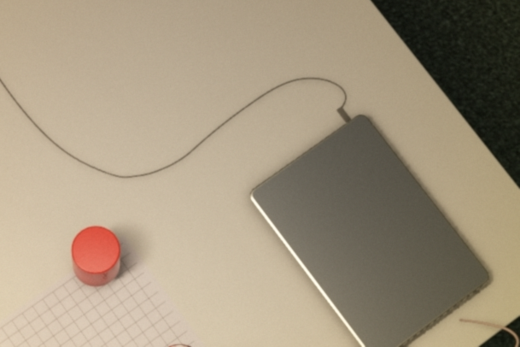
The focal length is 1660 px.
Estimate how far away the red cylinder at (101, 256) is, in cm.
224.8
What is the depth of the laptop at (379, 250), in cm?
235.0
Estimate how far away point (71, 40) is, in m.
2.44
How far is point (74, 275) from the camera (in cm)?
235.4
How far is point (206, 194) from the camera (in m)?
2.40
